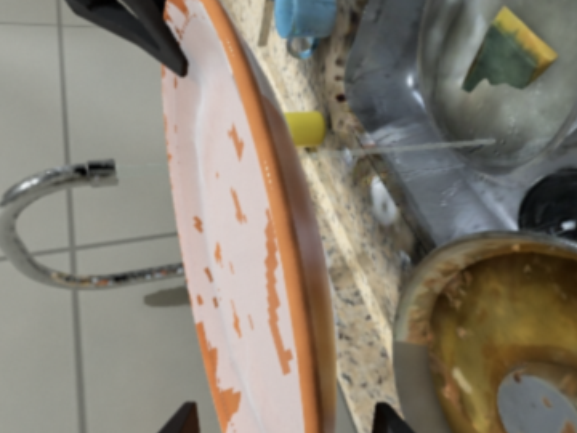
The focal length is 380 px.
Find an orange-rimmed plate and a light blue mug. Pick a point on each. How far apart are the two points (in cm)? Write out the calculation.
Orange-rimmed plate: pixel (270, 411), depth ~ 18.0 cm
Light blue mug: pixel (305, 12), depth ~ 53.9 cm
Offset in the image plane ~ 41.3 cm
Depth offset = 53.9 - 18.0 = 35.9 cm
Total distance = sqrt(offset in the image plane**2 + depth offset**2) = sqrt(41.3**2 + 35.9**2) = 54.7 cm
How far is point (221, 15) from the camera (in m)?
0.094
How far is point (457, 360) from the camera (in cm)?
36.1
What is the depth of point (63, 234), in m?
0.551
